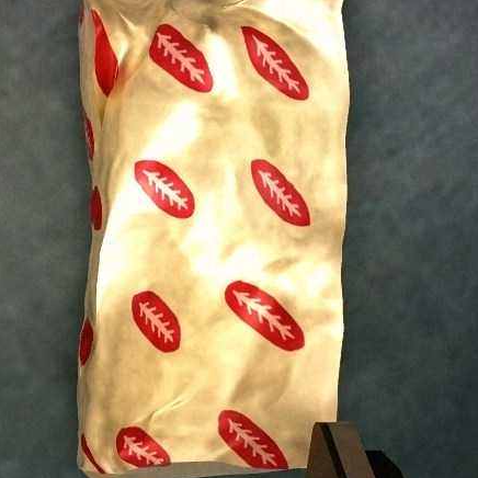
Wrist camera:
Q1. Which way should the end effector shift to line up with the red patterned package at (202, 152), left or right?
A1. right

Q2. How far should the end effector advance along its axis to be level with the red patterned package in cm?
A2. 6.1

Q3. Gripper vs the red patterned package in the camera picture: move up or move down to point straight at it?
A3. up

